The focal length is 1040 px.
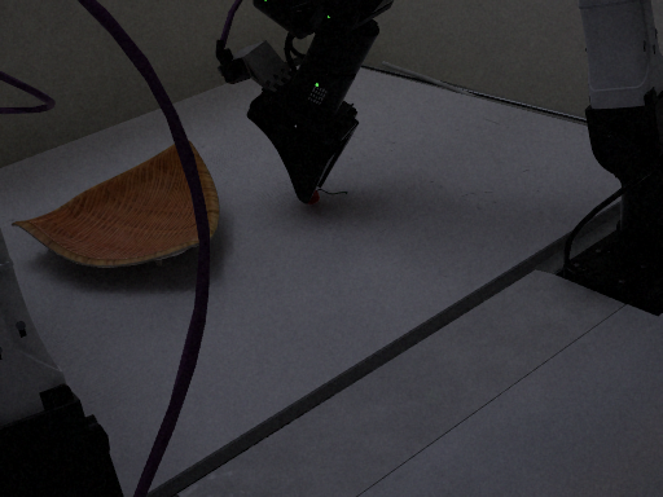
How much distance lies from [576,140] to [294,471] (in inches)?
26.00

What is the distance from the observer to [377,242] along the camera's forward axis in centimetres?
107.3

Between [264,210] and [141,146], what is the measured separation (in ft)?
0.95

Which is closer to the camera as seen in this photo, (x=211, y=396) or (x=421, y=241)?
(x=211, y=396)

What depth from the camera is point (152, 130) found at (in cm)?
143.1

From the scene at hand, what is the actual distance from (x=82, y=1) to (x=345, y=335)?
48.7 cm

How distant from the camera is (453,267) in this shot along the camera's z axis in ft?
3.32

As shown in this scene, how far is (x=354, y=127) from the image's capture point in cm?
113.4

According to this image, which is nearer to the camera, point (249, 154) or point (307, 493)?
point (307, 493)

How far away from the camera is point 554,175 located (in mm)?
1168

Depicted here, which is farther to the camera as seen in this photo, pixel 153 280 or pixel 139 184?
pixel 139 184

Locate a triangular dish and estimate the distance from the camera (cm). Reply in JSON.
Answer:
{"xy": [158, 194], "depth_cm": 117.4}

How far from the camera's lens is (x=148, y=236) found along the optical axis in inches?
44.18

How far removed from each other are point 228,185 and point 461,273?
1.180 feet

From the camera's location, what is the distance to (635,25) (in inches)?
34.15

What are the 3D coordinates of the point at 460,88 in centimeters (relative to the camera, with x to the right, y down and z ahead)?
(18.4, -22.9, 148.2)

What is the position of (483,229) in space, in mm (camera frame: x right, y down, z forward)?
(158, -19, 1073)

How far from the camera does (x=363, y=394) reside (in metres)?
0.82
